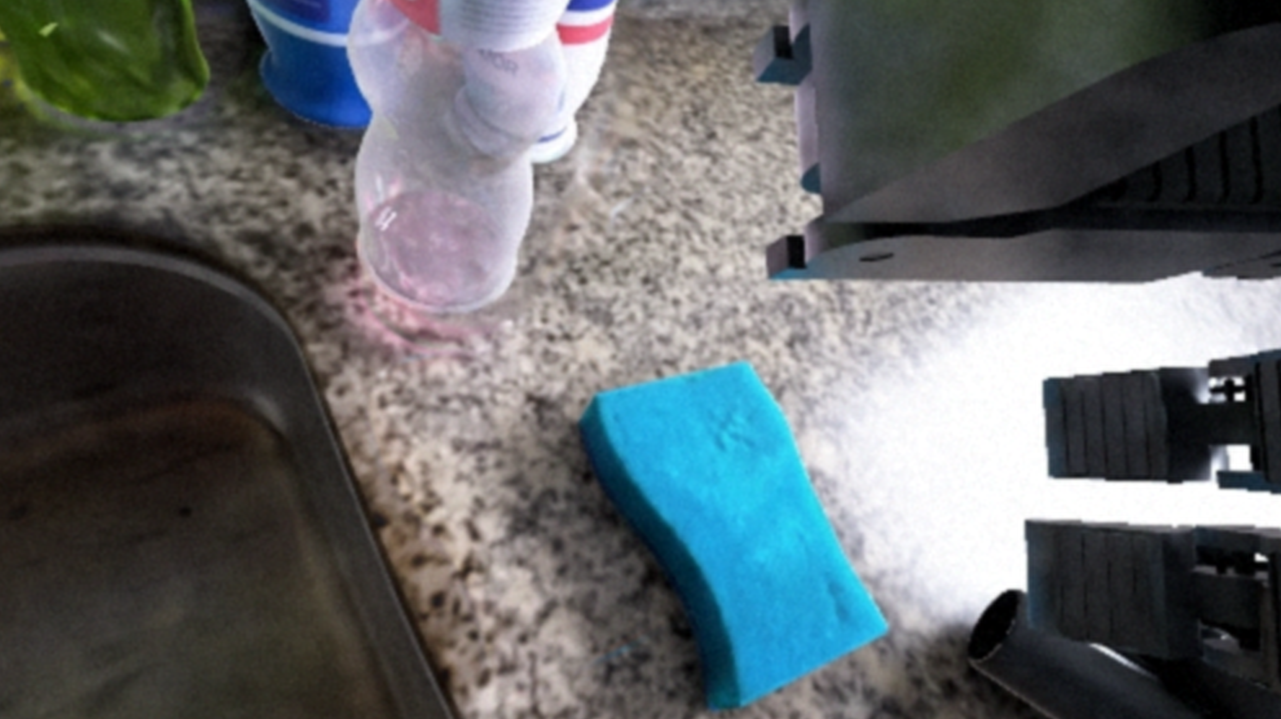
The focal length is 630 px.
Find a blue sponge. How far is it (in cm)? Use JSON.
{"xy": [731, 536], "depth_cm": 21.8}
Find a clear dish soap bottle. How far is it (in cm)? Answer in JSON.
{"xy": [456, 40], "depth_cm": 16.0}
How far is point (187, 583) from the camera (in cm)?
31.2
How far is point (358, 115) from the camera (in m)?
0.280
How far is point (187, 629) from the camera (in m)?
0.303
